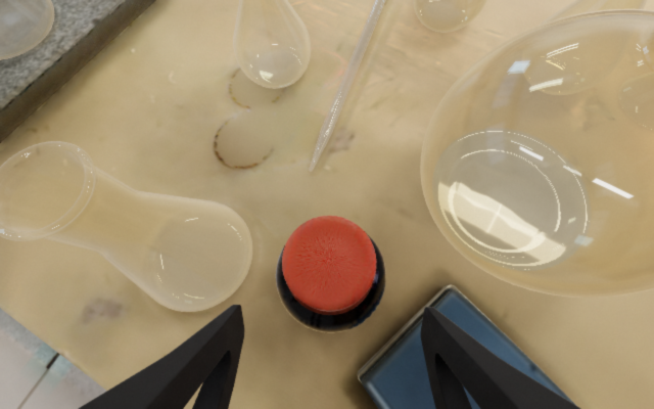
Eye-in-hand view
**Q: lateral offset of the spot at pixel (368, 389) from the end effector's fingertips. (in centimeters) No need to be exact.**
2 cm to the right.

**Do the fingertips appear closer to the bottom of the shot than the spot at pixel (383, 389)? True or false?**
False.

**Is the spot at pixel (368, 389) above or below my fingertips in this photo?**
Below.

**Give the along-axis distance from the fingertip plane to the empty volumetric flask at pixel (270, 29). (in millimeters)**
~135 mm.

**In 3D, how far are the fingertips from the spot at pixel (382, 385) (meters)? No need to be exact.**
~0.07 m.

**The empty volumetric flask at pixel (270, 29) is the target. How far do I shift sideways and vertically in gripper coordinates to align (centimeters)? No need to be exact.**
4 cm to the left, 11 cm up.

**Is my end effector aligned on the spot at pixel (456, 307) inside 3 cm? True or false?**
False.

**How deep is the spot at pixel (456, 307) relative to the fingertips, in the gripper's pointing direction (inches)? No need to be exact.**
~2 in.

